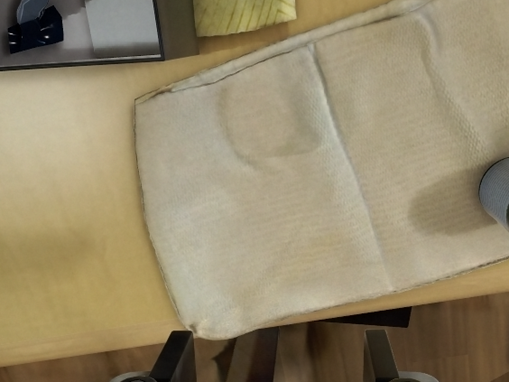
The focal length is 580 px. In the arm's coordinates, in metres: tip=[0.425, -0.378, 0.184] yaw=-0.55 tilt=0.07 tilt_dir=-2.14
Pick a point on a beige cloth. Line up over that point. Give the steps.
Beige cloth: at (449, 72)
Spot straight below the gripper: (295, 178)
Gap right in the picture ~ 0.115 m
Gap up in the picture ~ 0.080 m
Picture right, in the arm's axes = (cos(yaw), sin(yaw)) = (cos(-0.55), sin(-0.55)) = (0.853, -0.523)
Picture up, in the arm's axes = (-sin(yaw), cos(yaw)) = (0.523, 0.853)
Move = gap right * picture right + gap up * picture up = 0.115 * (0.853, -0.523) + 0.080 * (0.523, 0.853) = (0.140, 0.008) m
New position = tip + move = (0.425, -0.378) + (0.140, 0.008) = (0.565, -0.370) m
Distance to move = sqrt(0.140**2 + 0.008**2) = 0.140 m
Lined up before the move (within 0.02 m)? 0.140 >= 0.02, so no
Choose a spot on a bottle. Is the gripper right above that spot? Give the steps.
Bottle: at (500, 195)
Spot straight below the gripper: (295, 178)
Gap right in the picture ~ 0.148 m
Gap up in the picture ~ 0.000 m
Picture right, in the arm's axes = (cos(yaw), sin(yaw)) = (cos(-0.55), sin(-0.55)) = (0.853, -0.523)
Picture up, in the arm's axes = (-sin(yaw), cos(yaw)) = (0.523, 0.853)
Move = gap right * picture right + gap up * picture up = 0.148 * (0.853, -0.523) + 0.000 * (0.523, 0.853) = (0.126, -0.077) m
New position = tip + move = (0.425, -0.378) + (0.126, -0.077) = (0.551, -0.455) m
Distance to move = sqrt(0.126**2 + (-0.077)**2) = 0.148 m
Lined up (within 0.02 m)? 0.148 >= 0.02, so no
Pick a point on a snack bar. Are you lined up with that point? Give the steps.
Snack bar: at (31, 20)
Spot straight below the gripper: (295, 178)
Gap right in the picture ~ -0.176 m
Gap up in the picture ~ 0.114 m
Picture right, in the arm's axes = (cos(yaw), sin(yaw)) = (cos(-0.55), sin(-0.55)) = (0.853, -0.523)
Picture up, in the arm's axes = (-sin(yaw), cos(yaw)) = (0.523, 0.853)
Move = gap right * picture right + gap up * picture up = -0.176 * (0.853, -0.523) + 0.114 * (0.523, 0.853) = (-0.091, 0.189) m
New position = tip + move = (0.425, -0.378) + (-0.091, 0.189) = (0.334, -0.189) m
Distance to move = sqrt((-0.091)**2 + 0.189**2) = 0.210 m
Lined up (within 0.02 m)? 0.210 >= 0.02, so no
